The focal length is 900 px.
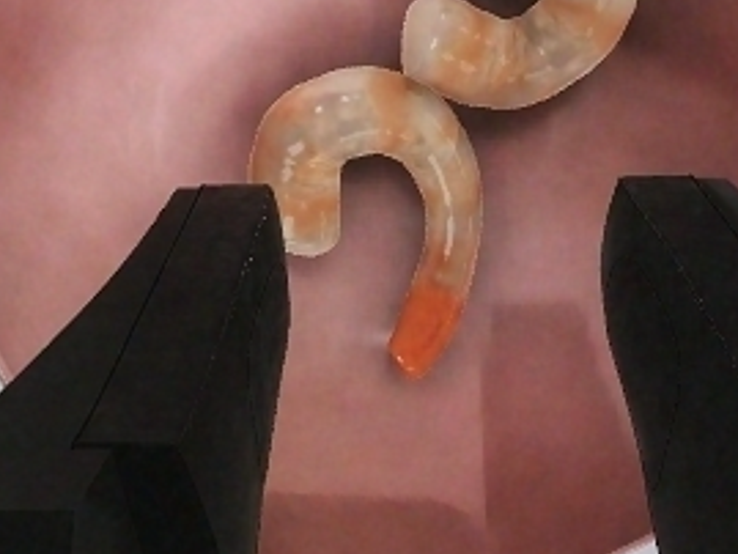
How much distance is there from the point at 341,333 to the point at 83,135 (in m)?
0.060

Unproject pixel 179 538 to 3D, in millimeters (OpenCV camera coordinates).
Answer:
(-16, 22, 78)

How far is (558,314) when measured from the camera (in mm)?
172

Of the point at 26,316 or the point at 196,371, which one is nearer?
the point at 196,371

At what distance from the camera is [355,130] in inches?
6.03

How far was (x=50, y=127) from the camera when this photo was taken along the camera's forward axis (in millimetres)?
139

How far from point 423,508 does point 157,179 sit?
0.241 ft

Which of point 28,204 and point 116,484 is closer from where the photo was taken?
point 116,484

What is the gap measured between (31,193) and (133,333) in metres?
0.060

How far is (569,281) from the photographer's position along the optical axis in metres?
0.172

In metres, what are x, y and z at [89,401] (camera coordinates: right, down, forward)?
(-0.024, 0.011, 0.078)

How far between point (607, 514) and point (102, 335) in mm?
92

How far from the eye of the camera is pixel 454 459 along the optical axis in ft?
0.537

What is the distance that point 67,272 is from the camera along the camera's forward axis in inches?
5.65

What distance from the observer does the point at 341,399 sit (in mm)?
170

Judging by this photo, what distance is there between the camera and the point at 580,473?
15.4cm

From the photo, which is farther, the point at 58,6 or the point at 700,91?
the point at 700,91
